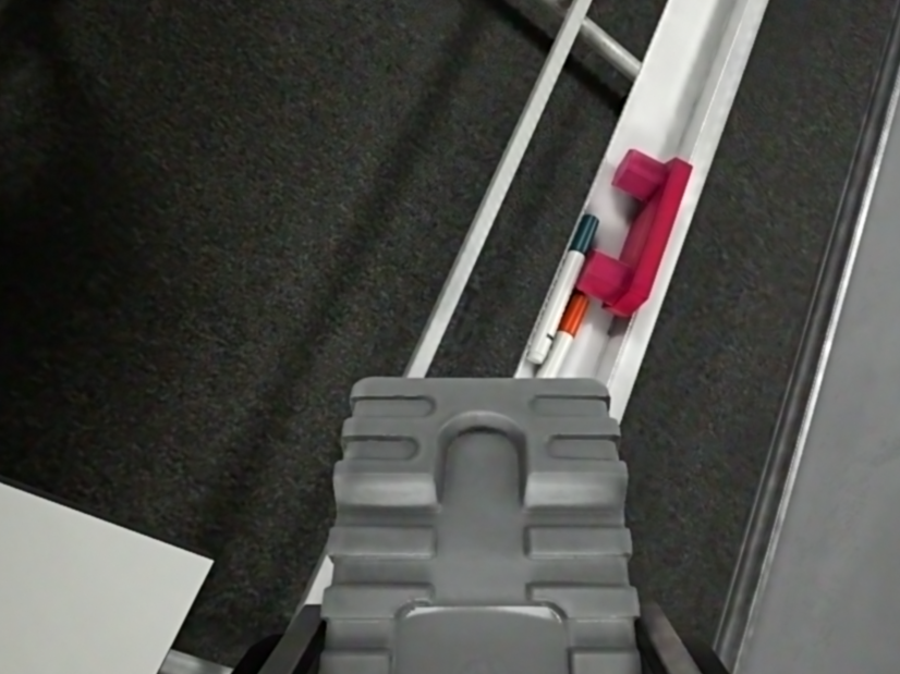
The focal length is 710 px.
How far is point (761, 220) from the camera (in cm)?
170.8
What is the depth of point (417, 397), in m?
0.149
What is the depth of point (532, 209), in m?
1.389
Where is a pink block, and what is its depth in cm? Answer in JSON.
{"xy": [648, 243], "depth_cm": 57.4}
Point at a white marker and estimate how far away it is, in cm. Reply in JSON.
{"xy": [556, 302], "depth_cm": 57.5}
